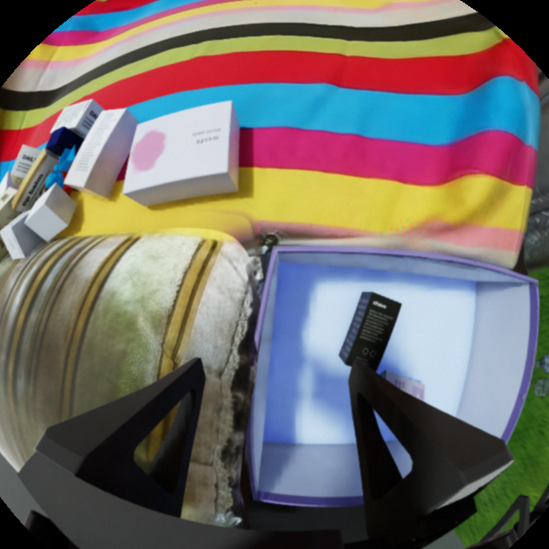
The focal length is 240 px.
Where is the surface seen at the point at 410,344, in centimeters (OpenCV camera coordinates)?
(17.8, 8.9, 26.6)

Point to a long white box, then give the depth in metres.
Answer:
(99,170), 0.162 metres

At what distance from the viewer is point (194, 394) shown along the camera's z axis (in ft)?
0.294

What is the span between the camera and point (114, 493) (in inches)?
1.18

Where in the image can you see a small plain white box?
(56, 205)

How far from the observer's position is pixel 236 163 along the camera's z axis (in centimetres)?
17.2

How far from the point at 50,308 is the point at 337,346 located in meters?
0.295

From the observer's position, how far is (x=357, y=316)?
0.255 metres

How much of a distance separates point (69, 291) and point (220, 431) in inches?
5.79

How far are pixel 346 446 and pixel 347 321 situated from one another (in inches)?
7.03

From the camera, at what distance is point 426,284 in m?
0.270

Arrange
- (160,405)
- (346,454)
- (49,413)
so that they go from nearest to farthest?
(160,405) → (49,413) → (346,454)

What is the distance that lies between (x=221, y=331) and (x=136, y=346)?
0.184ft

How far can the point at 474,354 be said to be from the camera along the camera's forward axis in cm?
24.5

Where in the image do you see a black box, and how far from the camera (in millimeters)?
[375,337], 231 millimeters

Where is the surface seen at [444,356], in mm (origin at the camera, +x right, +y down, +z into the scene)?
(240, 111, 260)

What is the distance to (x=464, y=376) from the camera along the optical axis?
0.835ft

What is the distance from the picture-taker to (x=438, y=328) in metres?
0.264

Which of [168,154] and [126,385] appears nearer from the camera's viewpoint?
[126,385]

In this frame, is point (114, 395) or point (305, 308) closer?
point (114, 395)
